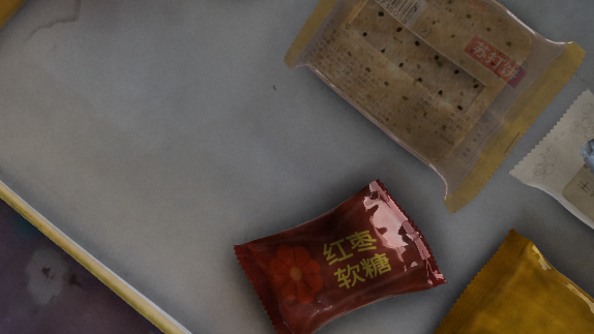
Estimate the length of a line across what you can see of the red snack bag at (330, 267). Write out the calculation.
True size ≈ 6.9 cm
Edges: (261, 300), (418, 228)
Apparent size = √((418 − 261)² + (300 − 228)²) = 173 px
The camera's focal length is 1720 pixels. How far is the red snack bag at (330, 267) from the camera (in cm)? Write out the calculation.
Depth = focal length × true size / apparent size = 1720 × 6.9 / 173 = 68.6 cm
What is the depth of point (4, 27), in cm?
72.9
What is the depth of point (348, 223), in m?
0.68
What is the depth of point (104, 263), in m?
0.70
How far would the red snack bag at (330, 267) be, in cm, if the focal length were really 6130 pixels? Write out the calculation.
Depth = focal length × true size / apparent size = 6130 × 6.9 / 173 = 244.5 cm
